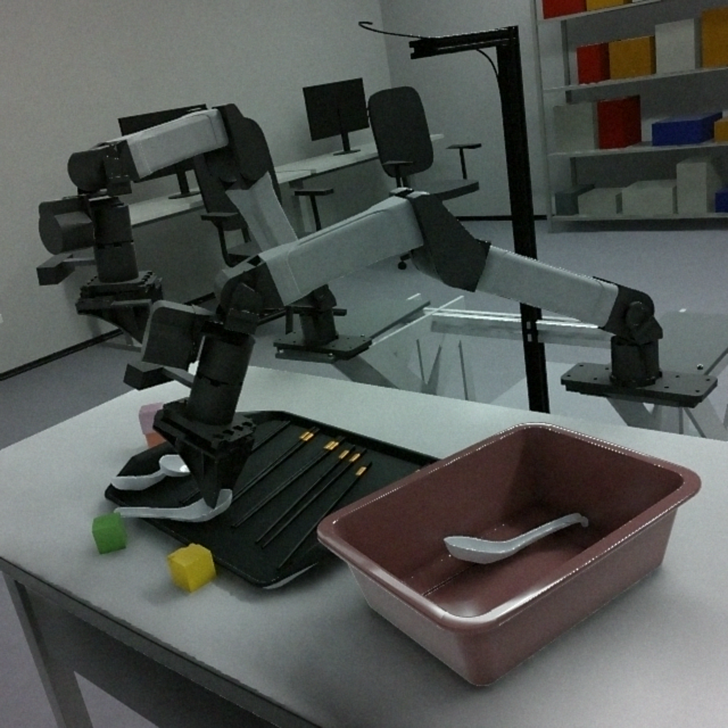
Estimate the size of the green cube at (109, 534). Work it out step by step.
True span: about 4.5 cm
Edges: (105, 515), (114, 551)
Span in the image = sqrt((114 - 105)^2 + (551 - 515)^2) = 37 px
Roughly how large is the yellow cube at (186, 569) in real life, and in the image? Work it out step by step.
True span: about 4.9 cm
Edges: (171, 577), (212, 558)
Span in the image = sqrt((212 - 171)^2 + (577 - 558)^2) = 45 px
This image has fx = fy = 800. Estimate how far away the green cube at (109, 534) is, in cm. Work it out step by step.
Depth = focal length * true span / span in the image = 800 * 4.5 / 37 = 97.3 cm
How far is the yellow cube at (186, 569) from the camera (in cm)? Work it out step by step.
Depth = focal length * true span / span in the image = 800 * 4.9 / 45 = 87.1 cm
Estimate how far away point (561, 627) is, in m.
0.672
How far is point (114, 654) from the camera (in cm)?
108.4
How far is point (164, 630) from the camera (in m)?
0.778
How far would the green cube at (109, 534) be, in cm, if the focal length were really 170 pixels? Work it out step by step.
Depth = focal length * true span / span in the image = 170 * 4.5 / 37 = 20.7 cm
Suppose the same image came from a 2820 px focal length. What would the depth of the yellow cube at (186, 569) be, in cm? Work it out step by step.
Depth = focal length * true span / span in the image = 2820 * 4.9 / 45 = 307.1 cm
